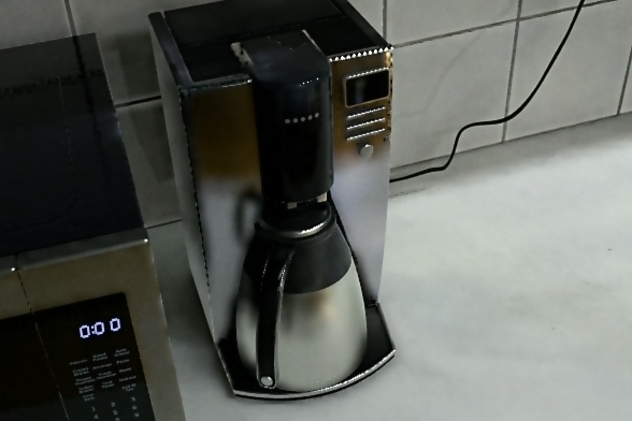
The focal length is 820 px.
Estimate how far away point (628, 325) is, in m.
0.961
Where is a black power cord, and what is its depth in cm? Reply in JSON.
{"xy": [401, 178], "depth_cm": 117.5}
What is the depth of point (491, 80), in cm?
120.3
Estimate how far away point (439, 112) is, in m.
1.212
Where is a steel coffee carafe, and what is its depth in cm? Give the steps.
Position in the image: (305, 307)
Edges: (237, 294), (361, 294)
Size in pixels = 361 − 237 = 124 px
Physical size ≈ 13.5 cm
Distance from the camera = focal length × physical size / size in pixels = 820 × 13.5 / 124 = 89.3 cm
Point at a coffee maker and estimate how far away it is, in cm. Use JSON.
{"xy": [313, 131], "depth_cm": 76.0}
